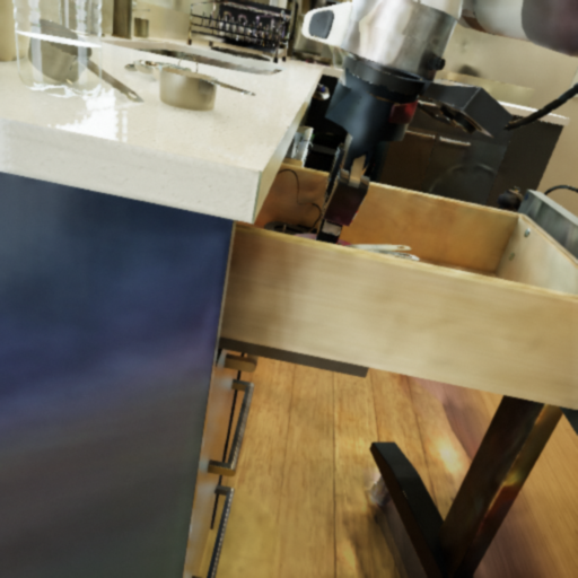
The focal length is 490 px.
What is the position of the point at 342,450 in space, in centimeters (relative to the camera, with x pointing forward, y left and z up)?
(138.4, -15.2, -46.0)

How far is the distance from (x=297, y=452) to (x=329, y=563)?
0.323 m

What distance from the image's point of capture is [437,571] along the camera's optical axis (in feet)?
3.021

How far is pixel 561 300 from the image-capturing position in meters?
0.398

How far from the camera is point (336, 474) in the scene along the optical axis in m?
1.302

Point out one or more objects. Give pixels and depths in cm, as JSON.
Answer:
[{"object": "beige measuring cup", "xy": [183, 88], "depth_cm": 44.6}, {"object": "black dish rack", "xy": [235, 15], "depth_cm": 199.6}]

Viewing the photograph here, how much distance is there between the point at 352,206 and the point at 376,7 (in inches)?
6.04

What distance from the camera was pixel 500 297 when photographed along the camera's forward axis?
0.401 metres

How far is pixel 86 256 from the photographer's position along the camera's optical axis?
36.2cm

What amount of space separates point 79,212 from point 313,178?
34.2 centimetres

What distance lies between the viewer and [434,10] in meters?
0.368

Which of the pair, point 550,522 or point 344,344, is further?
point 550,522

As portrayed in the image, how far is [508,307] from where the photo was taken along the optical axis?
0.404 meters

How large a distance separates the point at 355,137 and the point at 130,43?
1134 millimetres

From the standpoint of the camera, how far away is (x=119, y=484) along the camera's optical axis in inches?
18.38

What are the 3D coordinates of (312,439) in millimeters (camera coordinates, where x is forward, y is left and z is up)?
(1401, -67, -434)

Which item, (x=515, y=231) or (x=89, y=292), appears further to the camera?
(x=515, y=231)

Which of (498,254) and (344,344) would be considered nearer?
(344,344)
